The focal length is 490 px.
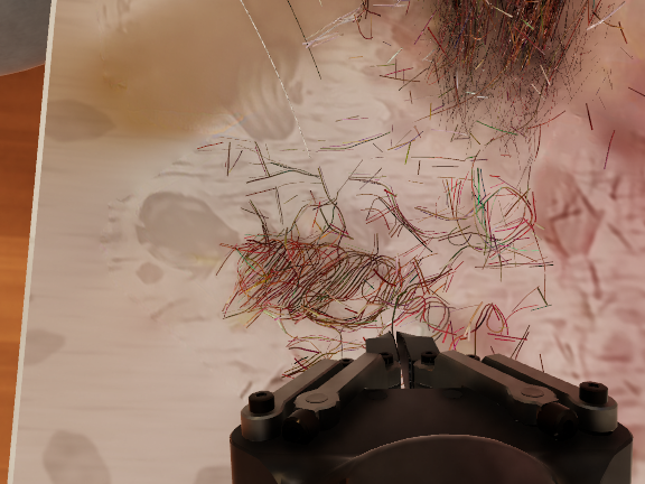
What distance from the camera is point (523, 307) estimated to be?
1.105 ft

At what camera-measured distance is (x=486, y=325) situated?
33.5 cm

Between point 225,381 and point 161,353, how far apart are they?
0.146 feet

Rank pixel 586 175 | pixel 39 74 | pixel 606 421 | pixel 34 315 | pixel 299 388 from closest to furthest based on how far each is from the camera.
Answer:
pixel 606 421, pixel 299 388, pixel 34 315, pixel 586 175, pixel 39 74

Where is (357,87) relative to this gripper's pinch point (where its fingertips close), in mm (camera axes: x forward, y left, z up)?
(106, 9, 148)

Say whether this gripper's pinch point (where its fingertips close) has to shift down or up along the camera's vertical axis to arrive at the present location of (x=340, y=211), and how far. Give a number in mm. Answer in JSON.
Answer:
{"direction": "up", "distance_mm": 64}

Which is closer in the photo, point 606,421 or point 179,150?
point 606,421

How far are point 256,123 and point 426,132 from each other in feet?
0.378

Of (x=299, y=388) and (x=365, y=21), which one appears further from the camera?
(x=365, y=21)

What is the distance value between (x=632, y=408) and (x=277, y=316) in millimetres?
260

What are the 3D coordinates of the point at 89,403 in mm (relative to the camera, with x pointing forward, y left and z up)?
(319, 147, -102)

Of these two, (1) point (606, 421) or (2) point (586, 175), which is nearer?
(1) point (606, 421)

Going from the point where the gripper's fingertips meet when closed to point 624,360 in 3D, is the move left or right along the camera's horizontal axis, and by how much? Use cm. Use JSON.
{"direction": "right", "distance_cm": 18.2}

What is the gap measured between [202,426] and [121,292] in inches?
3.93

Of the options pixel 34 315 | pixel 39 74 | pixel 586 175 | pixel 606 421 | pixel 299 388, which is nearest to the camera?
pixel 606 421

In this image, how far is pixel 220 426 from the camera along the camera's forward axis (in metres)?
0.323

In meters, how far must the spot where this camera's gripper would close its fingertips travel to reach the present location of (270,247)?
0.123

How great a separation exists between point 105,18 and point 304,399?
307 millimetres

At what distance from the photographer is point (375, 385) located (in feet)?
0.477

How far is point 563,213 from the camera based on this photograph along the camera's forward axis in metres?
0.342

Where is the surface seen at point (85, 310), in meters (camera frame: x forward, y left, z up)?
(0.320, 0.149, -0.044)

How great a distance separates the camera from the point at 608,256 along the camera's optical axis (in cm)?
34.3

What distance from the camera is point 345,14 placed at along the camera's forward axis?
0.337 metres

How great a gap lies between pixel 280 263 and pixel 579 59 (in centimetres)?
25.8

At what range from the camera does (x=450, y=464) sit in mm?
78

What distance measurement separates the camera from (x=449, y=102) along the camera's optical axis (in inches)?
13.35

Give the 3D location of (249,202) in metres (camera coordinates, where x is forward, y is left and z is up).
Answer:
(0.328, 0.048, 0.026)
